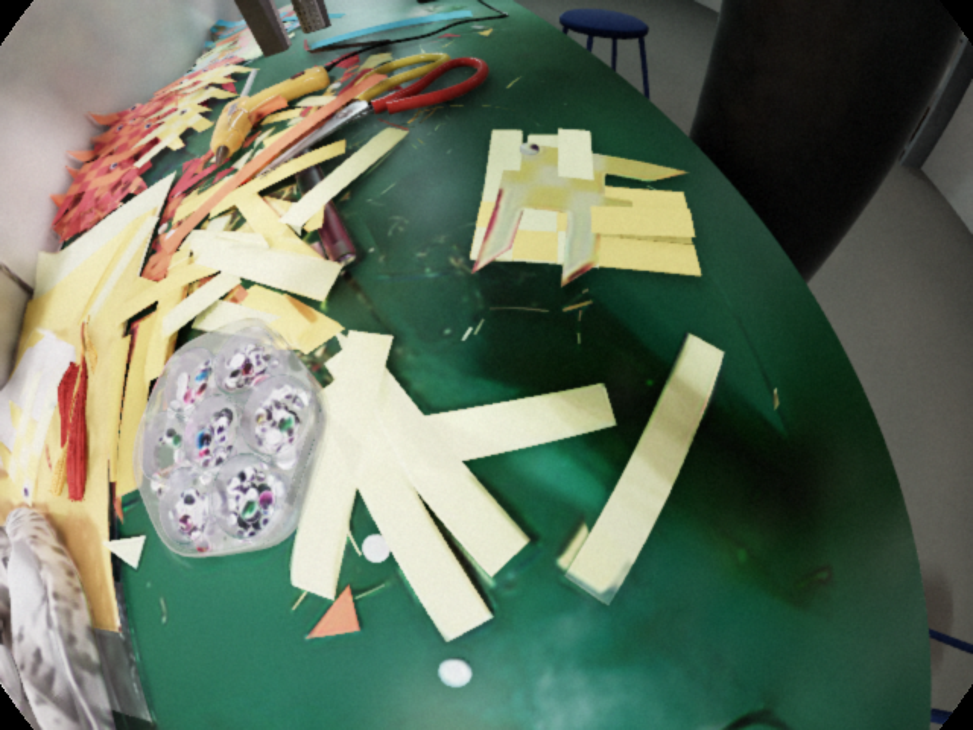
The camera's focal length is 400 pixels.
When you look at this photo, can you tell me which of the two, the pale strip seen at <427, 472> or the long orange paper strip seen at <333, 104>, is positioned farther away from the camera that took it? Use a full sentence.
Answer: Of the pale strip seen at <427, 472> and the long orange paper strip seen at <333, 104>, the one sitting further away is the long orange paper strip.
the pale strip seen at <427, 472>, width
No need to be exact. Use a full sentence.
Answer: The pale strip seen at <427, 472> has a width of 2 cm.
Depth reading at the white paper seen at <50, 352>? No need to be exact. Use a full sentence.
Answer: The photo places the white paper seen at <50, 352> at a depth of 18 cm.
What depth does the camera see the yellow paper sheet seen at <73, 530> at? No need to be exact. Use a full sentence.
Answer: From the lens, the yellow paper sheet seen at <73, 530> is about 12 cm away.
